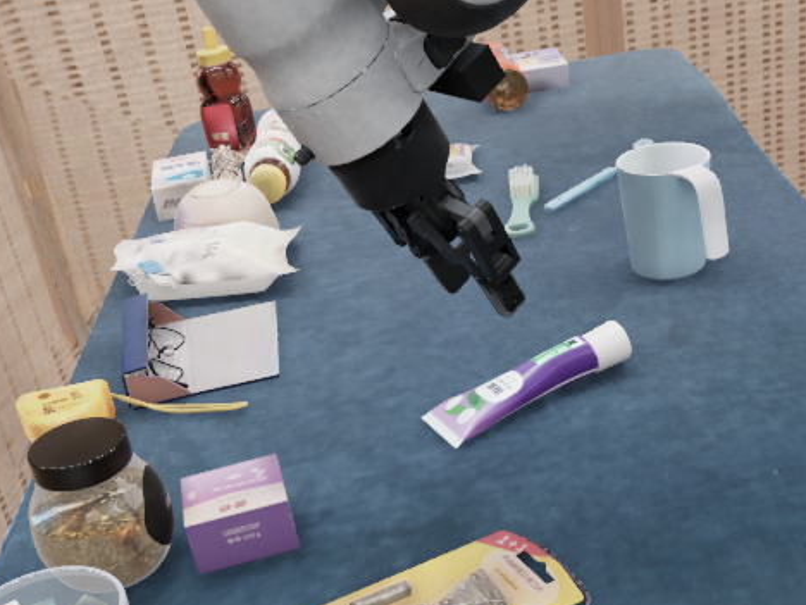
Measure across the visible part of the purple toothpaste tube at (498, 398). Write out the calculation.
True size ≈ 13.8 cm
Edge pixels: (436, 432), (592, 348)
Size in pixels = √((592 − 436)² + (432 − 348)²) = 177 px
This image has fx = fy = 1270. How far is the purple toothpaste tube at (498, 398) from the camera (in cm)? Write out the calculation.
Distance from the camera = focal length × true size ÷ size in pixels = 1270 × 13.8 ÷ 177 = 99.0 cm
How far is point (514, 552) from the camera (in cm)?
79.9
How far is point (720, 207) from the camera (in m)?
1.051
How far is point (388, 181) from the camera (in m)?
0.798
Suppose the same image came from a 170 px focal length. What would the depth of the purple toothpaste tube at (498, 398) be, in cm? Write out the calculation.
Distance from the camera = focal length × true size ÷ size in pixels = 170 × 13.8 ÷ 177 = 13.3 cm
